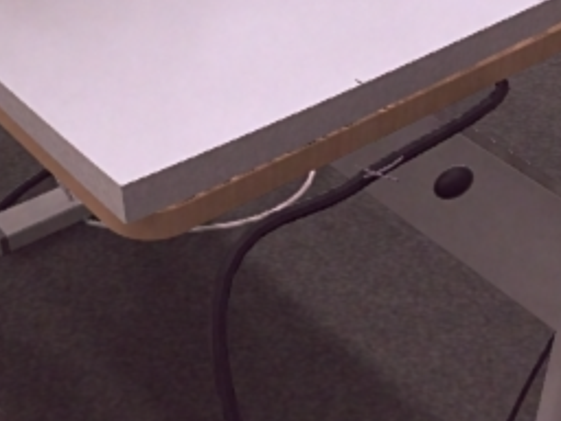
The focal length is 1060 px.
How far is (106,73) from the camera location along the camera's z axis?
49.7 centimetres

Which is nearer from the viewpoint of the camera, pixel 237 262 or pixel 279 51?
pixel 237 262

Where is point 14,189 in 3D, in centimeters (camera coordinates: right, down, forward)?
(-36.4, -2.8, 147.0)

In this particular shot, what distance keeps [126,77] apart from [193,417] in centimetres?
73.5

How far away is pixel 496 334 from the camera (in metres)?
1.262

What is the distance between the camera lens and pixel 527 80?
5.574ft

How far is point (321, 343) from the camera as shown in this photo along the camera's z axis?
4.115 feet

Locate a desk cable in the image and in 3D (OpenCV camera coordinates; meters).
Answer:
(294,211), at (0.006, 0.001, 0.466)

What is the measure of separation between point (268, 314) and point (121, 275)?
0.200 metres

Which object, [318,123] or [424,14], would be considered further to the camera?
[424,14]

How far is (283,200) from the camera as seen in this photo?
4.807 feet

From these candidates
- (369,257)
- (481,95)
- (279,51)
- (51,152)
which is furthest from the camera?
(481,95)

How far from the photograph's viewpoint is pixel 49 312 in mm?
1300

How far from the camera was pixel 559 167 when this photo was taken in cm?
151.8

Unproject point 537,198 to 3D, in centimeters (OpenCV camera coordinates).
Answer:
(21.1, -1.0, 86.8)

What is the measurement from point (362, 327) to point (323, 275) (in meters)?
0.104

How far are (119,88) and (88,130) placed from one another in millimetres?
35

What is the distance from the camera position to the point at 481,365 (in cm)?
122.4
